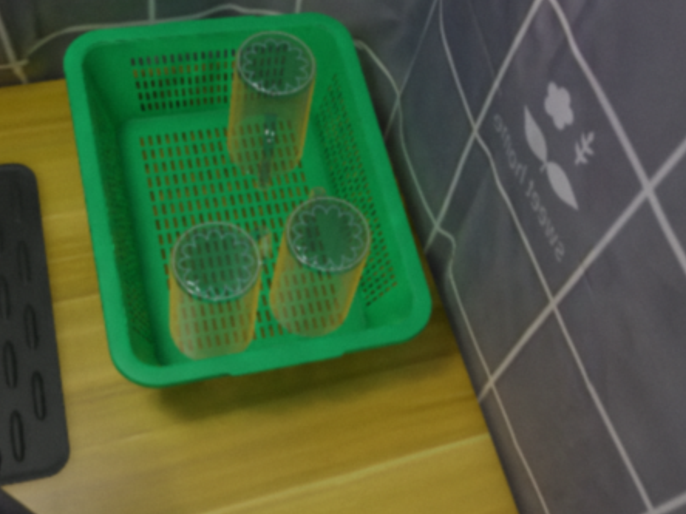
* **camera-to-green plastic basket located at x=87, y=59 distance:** 33.9 inches
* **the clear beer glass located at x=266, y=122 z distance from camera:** 32.8 inches
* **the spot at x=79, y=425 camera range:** 31.7 inches
